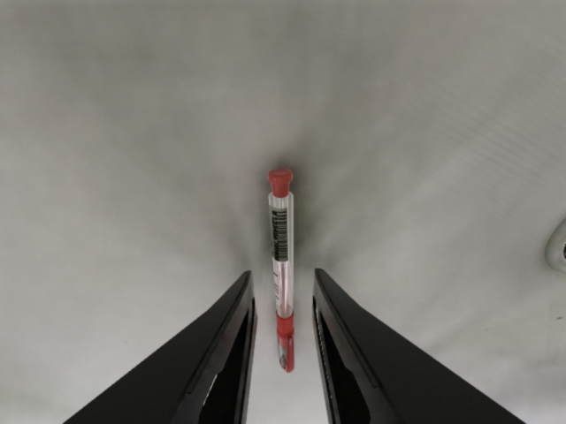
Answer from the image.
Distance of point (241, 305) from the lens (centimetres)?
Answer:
6.9 centimetres
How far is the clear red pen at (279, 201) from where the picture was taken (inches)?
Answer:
2.9 inches
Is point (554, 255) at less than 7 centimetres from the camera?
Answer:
no
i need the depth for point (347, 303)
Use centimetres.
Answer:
6.3 centimetres
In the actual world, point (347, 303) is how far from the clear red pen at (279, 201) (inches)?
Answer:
1.6 inches
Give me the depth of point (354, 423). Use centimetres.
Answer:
6.2 centimetres
